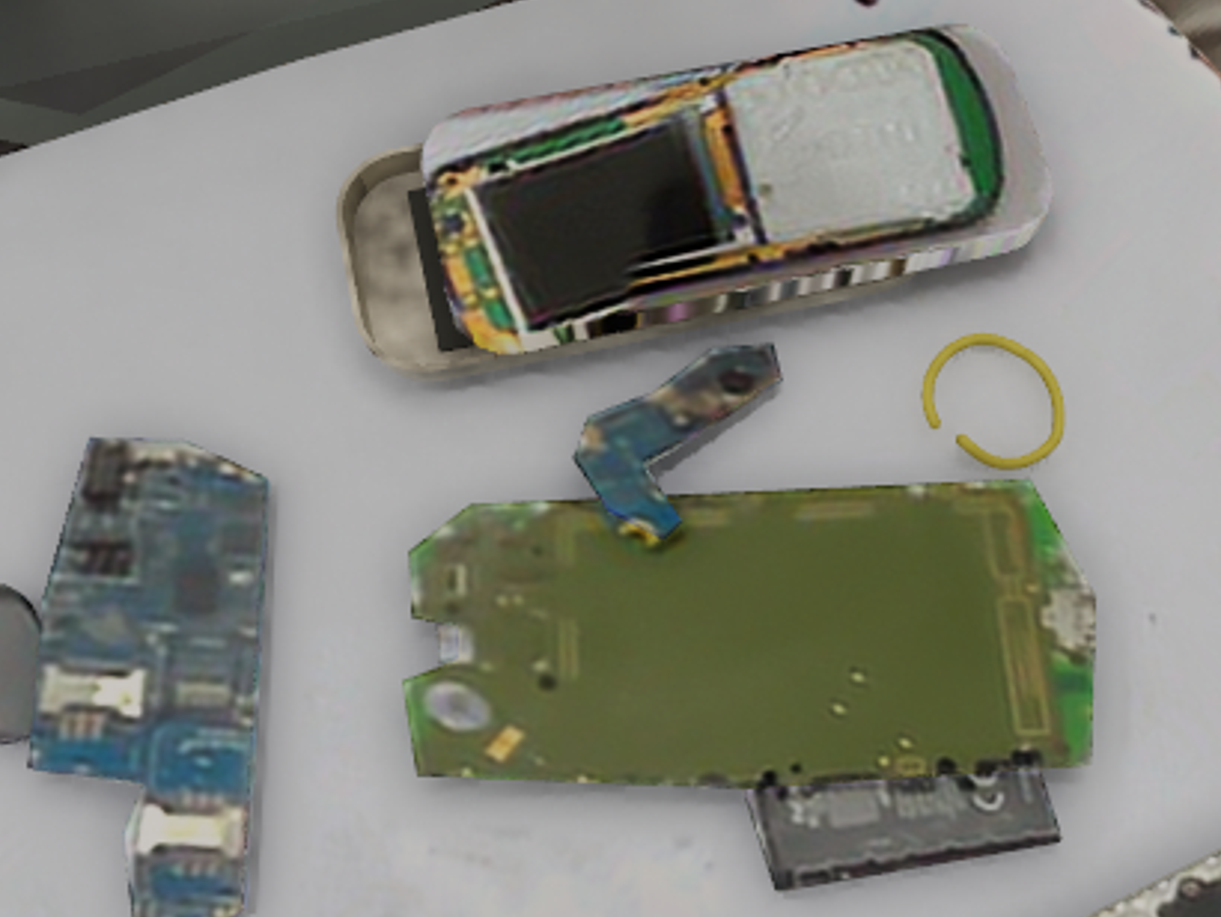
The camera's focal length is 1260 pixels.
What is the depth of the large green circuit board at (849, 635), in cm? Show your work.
Actual size ~ 12.0 cm
Edge pixels: (438, 654), (1095, 624)
Apparent size = sqrt((1095 - 438)**2 + (654 - 624)**2) = 658 px
Distance = focal length * actual size / apparent size = 1260 * 12.0 / 658 = 23.0 cm
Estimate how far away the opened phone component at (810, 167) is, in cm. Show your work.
Actual size ~ 11.9 cm
Edge pixels: (435, 242), (1032, 123)
Apparent size = sqrt((1032 - 435)**2 + (242 - 123)**2) = 609 px
Distance = focal length * actual size / apparent size = 1260 * 11.9 / 609 = 24.6 cm
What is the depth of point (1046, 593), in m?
0.233
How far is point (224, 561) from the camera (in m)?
0.230
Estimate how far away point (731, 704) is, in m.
0.225
